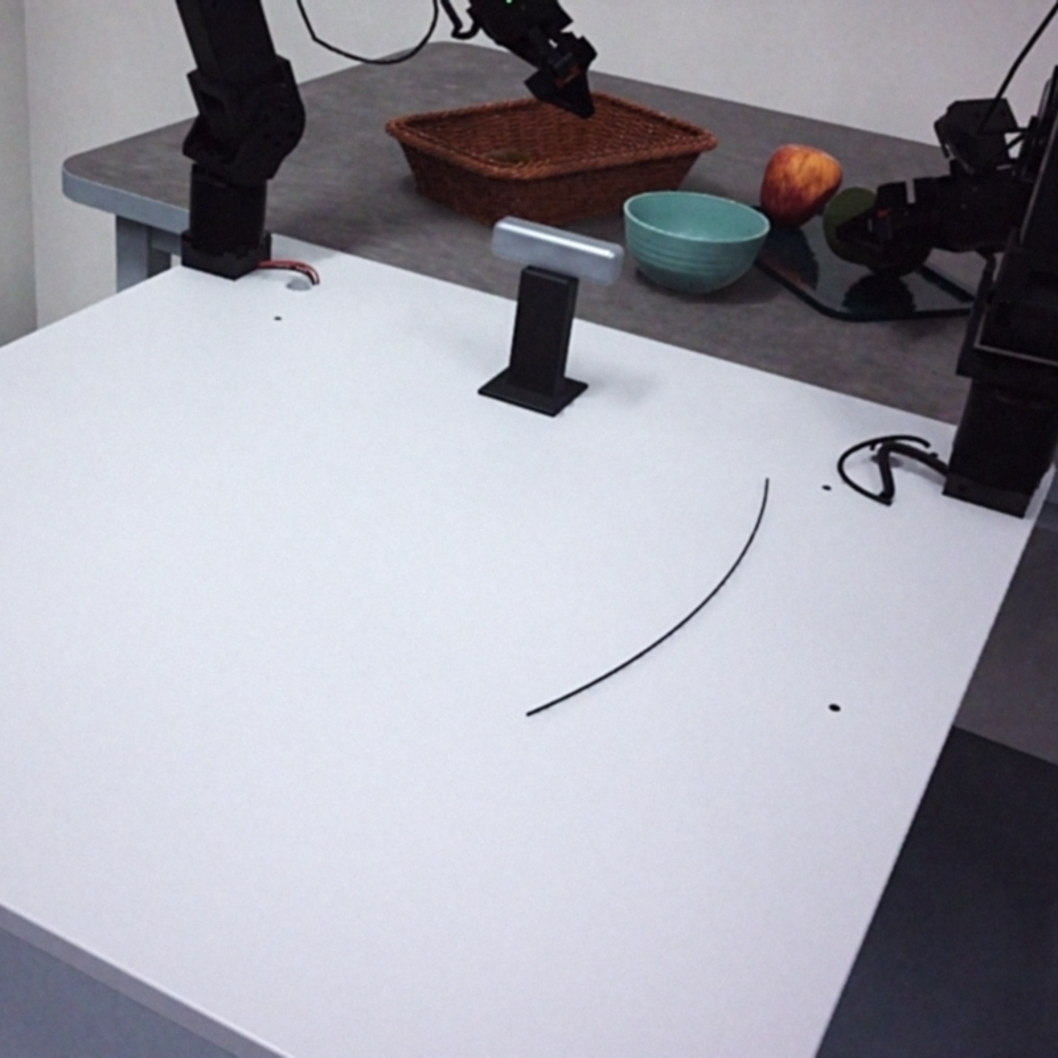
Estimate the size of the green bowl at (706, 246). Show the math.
True size ≈ 11.0 cm
Edges: (627, 243), (762, 243)
Size in pixels = 762 - 627 = 135 px
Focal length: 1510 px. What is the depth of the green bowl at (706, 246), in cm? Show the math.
Distance = focal length · true size / size in pixels = 1510 · 11.0 / 135 = 123.0 cm
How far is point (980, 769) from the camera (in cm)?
196.1
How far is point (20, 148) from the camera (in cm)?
248.2
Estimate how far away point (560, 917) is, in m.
0.628
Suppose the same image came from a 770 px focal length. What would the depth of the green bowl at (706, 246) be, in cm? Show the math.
Distance = focal length · true size / size in pixels = 770 · 11.0 / 135 = 62.7 cm
